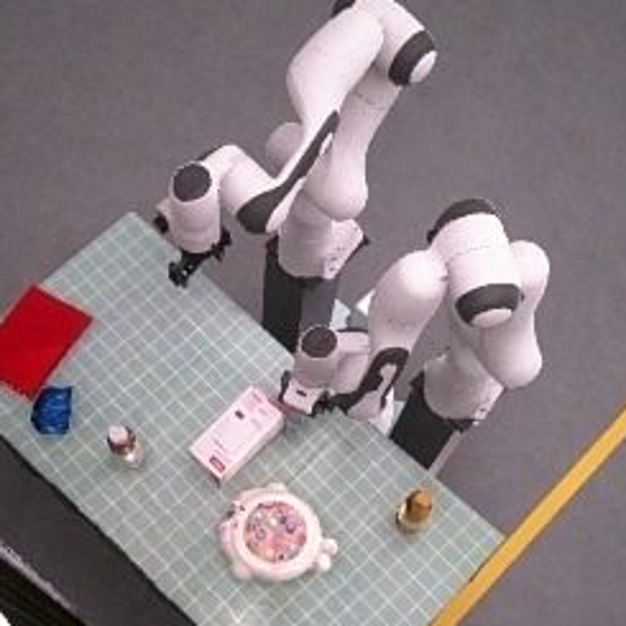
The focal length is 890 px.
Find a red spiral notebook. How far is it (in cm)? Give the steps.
Pixel: (37, 348)
Edge pixels: (2, 320), (58, 363)
Apparent size = √((58 − 2)² + (363 − 320)²) = 71 px
Actual size ≈ 17.6 cm
Distance = focal length × actual size / apparent size = 890 × 17.6 / 71 = 220.6 cm
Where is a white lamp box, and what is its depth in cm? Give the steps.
Pixel: (226, 448)
Edge pixels: (204, 468), (271, 401)
Apparent size = √((271 − 204)² + (468 − 401)²) = 95 px
Actual size ≈ 21.4 cm
Distance = focal length × actual size / apparent size = 890 × 21.4 / 95 = 200.5 cm
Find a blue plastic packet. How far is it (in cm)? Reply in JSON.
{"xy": [49, 420], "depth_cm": 203.1}
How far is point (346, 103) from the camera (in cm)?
176.6
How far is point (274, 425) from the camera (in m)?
1.998
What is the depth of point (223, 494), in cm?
200.8
